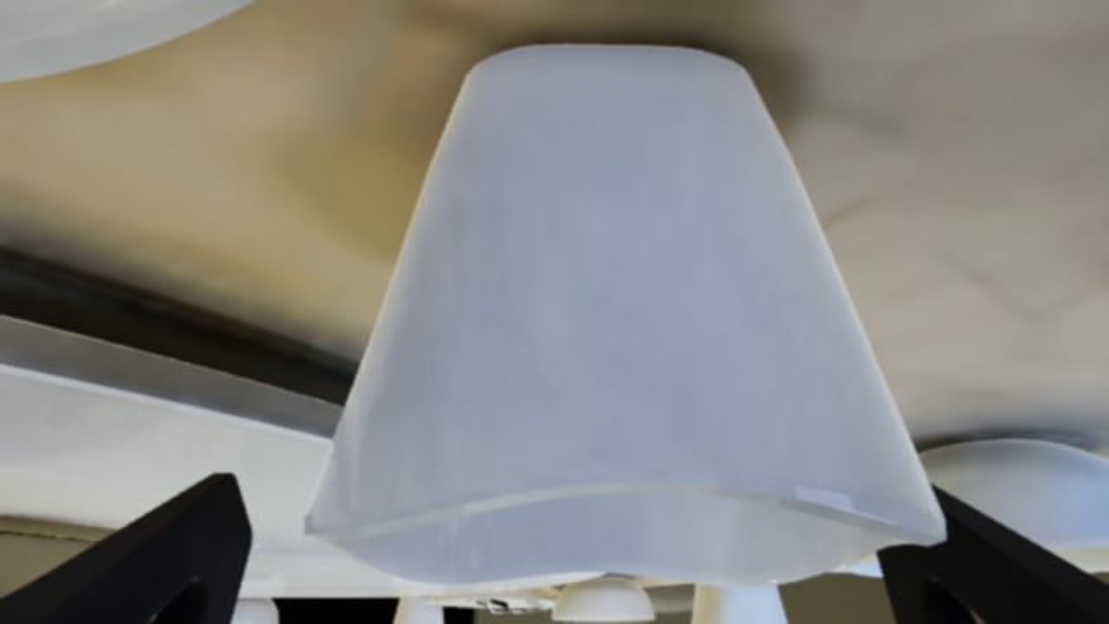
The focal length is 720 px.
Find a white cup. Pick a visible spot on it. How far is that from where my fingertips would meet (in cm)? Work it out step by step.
Where the fingertips would meet: pixel (563, 503), depth ≈ 10.9 cm
White cup: pixel (664, 354), depth ≈ 6.5 cm
Forward = object depth - fingertip depth = 6.5 - 10.9 = -4.4 cm
Right of the fingertips ≈ 0.9 cm
Down from the fingertips ≈ -2.5 cm
Straight-line distance = √(forward² + right² + down²) = √((-4.4)² + 0.9² + (-2.5)²) = 5.1 cm
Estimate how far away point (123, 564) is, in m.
0.079
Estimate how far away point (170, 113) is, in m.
0.112
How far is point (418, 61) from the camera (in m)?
0.102
